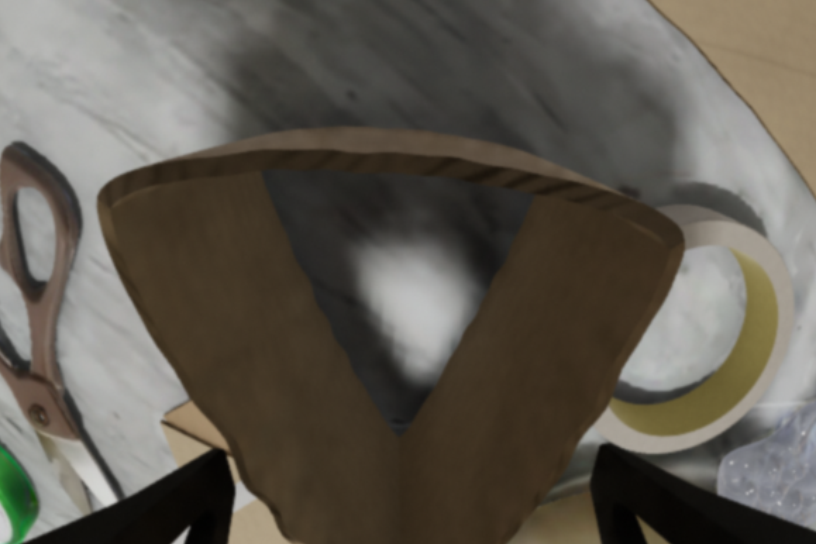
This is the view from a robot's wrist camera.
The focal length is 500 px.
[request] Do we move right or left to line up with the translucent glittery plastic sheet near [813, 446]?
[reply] right
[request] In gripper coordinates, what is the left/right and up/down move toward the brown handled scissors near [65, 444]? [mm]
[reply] 165 mm to the left, 51 mm down
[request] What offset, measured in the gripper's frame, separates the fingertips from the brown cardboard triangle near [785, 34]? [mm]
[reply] 139 mm to the right, 123 mm up, 69 mm forward
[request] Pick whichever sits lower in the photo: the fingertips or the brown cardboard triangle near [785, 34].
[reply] the fingertips
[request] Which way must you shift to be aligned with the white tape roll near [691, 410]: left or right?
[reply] right
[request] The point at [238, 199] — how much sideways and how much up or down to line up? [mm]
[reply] 46 mm to the left, 57 mm up
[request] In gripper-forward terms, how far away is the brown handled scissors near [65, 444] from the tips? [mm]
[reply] approx. 66 mm
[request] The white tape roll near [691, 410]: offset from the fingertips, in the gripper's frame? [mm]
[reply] 116 mm to the right, 31 mm down, 60 mm forward
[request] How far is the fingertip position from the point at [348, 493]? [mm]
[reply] approx. 29 mm
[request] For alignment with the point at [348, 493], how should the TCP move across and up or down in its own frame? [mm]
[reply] 18 mm to the left, 19 mm down
